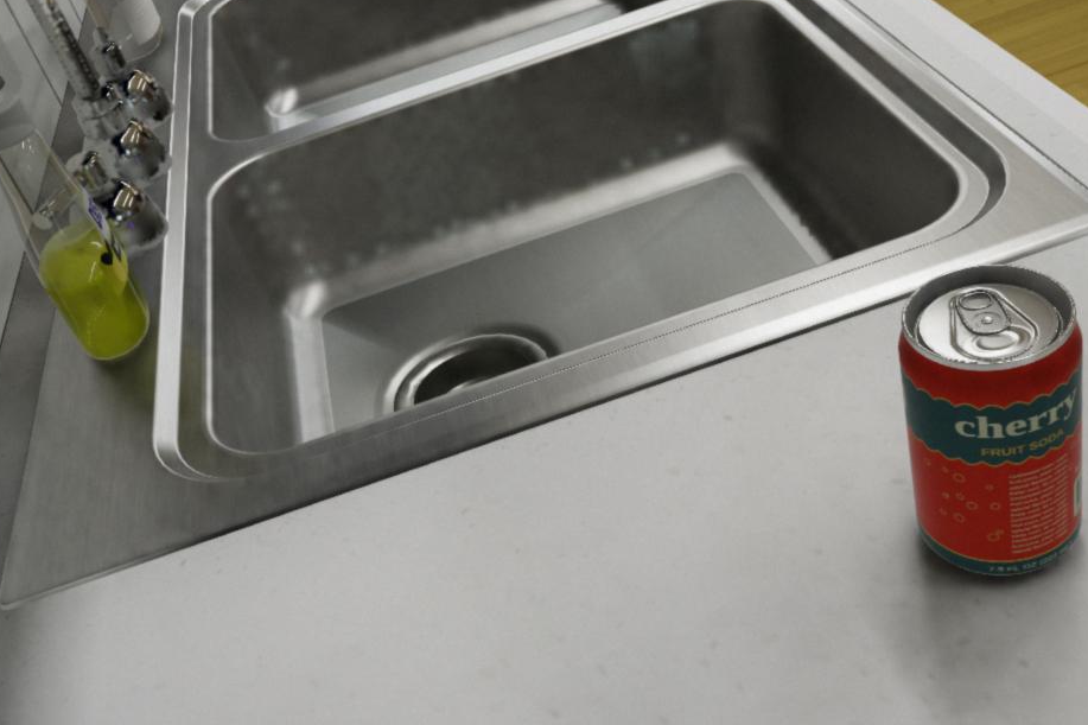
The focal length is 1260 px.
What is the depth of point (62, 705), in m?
0.519
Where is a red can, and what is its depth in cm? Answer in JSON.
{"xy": [1020, 500], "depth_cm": 42.0}
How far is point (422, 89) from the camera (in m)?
0.921
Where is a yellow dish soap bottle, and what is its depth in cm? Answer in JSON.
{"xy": [70, 274], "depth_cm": 67.3}
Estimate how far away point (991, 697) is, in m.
0.413
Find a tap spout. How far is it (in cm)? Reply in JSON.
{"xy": [86, 80], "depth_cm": 85.9}
